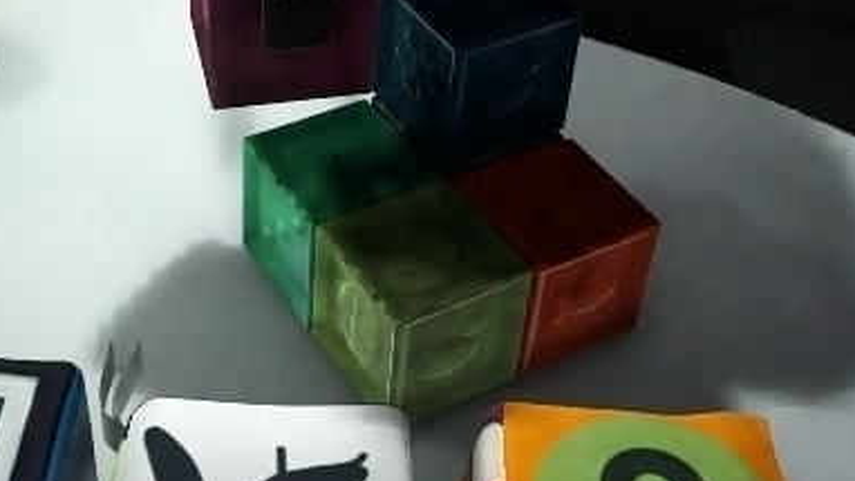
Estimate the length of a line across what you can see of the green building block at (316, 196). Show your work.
True size: about 7.5 cm
Edges: (253, 257), (391, 125)
Size in the image = sqrt((391 - 253)^2 + (257 - 125)^2) = 191 px
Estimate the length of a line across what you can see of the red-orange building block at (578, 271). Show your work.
True size: about 7.4 cm
Edges: (536, 150), (602, 341)
Size in the image = sqrt((602 - 536)^2 + (341 - 150)^2) = 202 px
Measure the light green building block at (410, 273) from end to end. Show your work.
True size: about 7.5 cm
Edges: (379, 201), (464, 397)
Size in the image = sqrt((464 - 379)^2 + (397 - 201)^2) = 214 px
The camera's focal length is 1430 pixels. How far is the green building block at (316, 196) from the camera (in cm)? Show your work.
Depth = focal length * true size / size in the image = 1430 * 7.5 / 191 = 56.2 cm
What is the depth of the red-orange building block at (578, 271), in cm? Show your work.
Depth = focal length * true size / size in the image = 1430 * 7.4 / 202 = 52.4 cm
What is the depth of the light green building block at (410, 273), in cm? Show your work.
Depth = focal length * true size / size in the image = 1430 * 7.5 / 214 = 50.1 cm
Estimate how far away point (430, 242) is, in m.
0.49
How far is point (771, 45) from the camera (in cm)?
196.7
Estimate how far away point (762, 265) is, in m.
0.56
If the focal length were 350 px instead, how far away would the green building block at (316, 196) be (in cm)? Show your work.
Depth = focal length * true size / size in the image = 350 * 7.5 / 191 = 13.7 cm
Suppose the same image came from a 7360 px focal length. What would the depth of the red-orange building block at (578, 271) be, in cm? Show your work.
Depth = focal length * true size / size in the image = 7360 * 7.4 / 202 = 269.6 cm
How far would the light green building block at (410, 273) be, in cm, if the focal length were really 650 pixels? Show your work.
Depth = focal length * true size / size in the image = 650 * 7.5 / 214 = 22.8 cm
